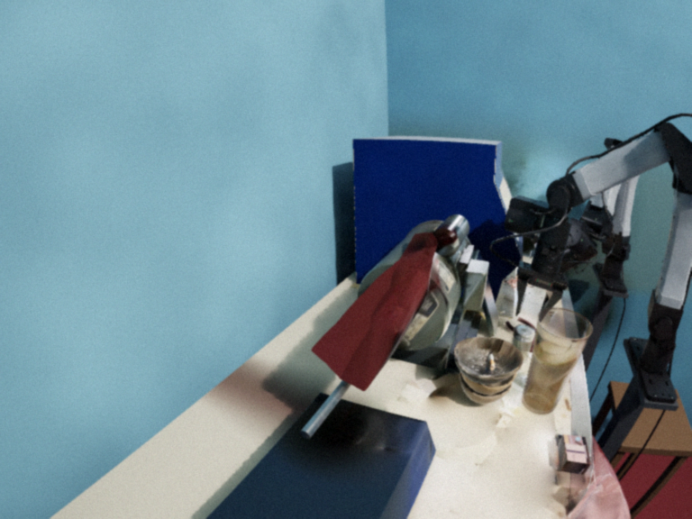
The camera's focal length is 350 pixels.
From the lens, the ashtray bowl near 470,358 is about 514 mm away.
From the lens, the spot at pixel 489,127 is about 1041 mm away.
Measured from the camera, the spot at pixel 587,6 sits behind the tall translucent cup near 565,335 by 258 mm.
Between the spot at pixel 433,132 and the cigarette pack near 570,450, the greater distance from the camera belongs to the spot at pixel 433,132.
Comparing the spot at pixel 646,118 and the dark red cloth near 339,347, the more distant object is the spot at pixel 646,118.
